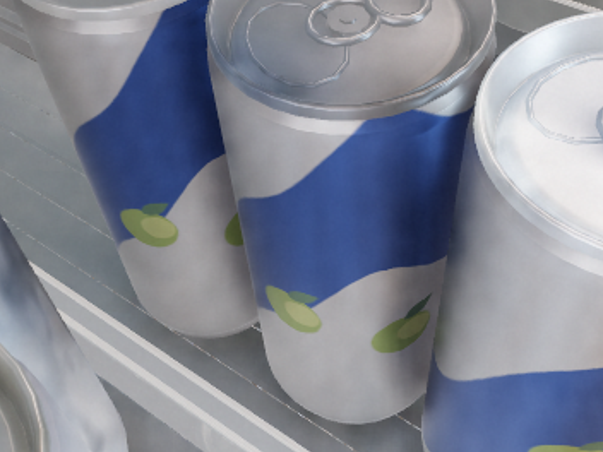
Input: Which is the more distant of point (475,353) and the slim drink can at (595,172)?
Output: Point (475,353).
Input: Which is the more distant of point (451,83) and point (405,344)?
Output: Point (405,344).
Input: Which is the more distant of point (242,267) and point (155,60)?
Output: Point (242,267).
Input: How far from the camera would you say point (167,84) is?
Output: 0.162 m.
